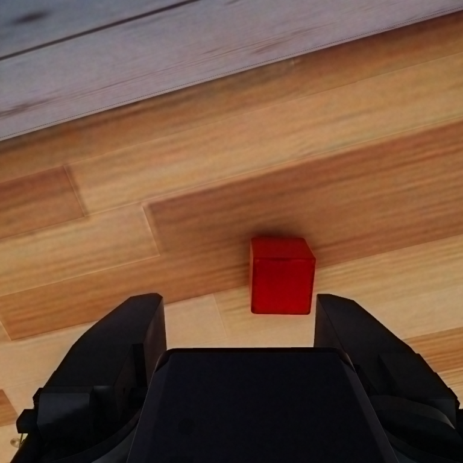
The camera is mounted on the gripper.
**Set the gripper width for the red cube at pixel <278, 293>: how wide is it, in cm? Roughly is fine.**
3 centimeters.

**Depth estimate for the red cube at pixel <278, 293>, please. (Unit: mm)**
165 millimeters.

